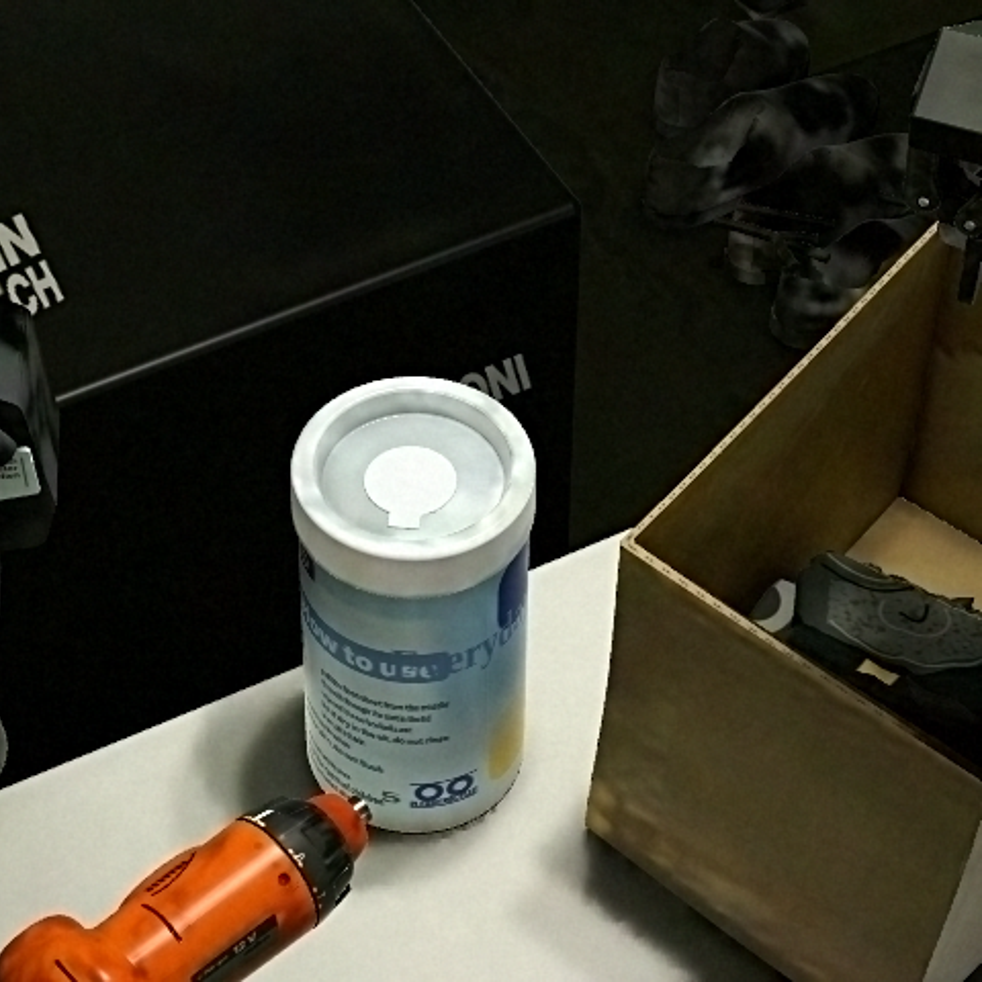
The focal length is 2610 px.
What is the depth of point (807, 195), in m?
2.78
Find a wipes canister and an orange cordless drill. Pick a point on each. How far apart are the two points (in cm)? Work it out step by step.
Wipes canister: at (447, 745), depth ≈ 122.5 cm
Orange cordless drill: at (258, 872), depth ≈ 97.0 cm
Offset in the image plane ≈ 8.5 cm
Depth offset = 122.5 - 97.0 = 25.5 cm
Straight-line distance = √(offset in the image plane² + depth offset²) = √(8.5² + 25.5²) = 26.9 cm
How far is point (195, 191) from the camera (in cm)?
214.1
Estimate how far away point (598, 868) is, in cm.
126.3
